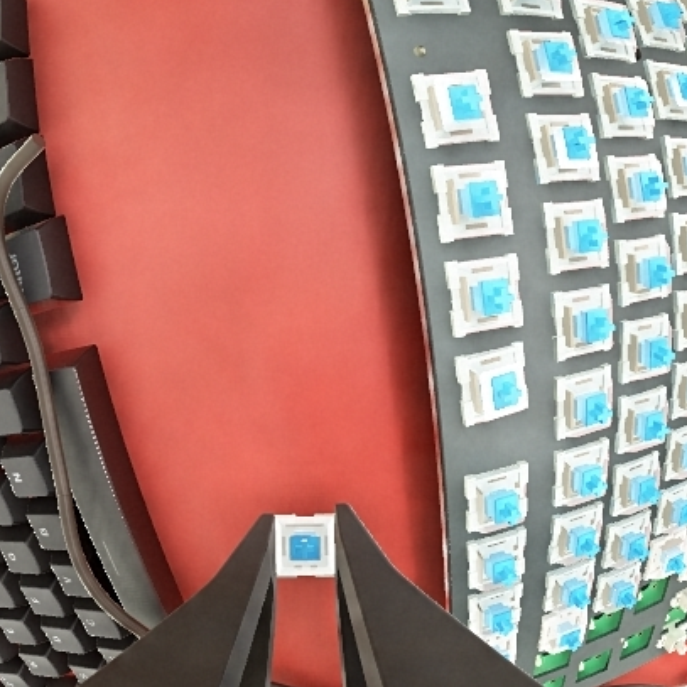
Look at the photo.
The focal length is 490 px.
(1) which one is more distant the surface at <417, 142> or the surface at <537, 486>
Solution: The surface at <537, 486> is more distant.
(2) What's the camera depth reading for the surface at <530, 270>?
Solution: Somewhere near 0.096m.
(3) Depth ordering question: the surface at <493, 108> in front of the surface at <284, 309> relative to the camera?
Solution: yes
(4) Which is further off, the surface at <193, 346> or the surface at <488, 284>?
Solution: The surface at <193, 346> lies farther out.
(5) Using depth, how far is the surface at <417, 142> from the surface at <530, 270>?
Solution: Looks like 0.035m.
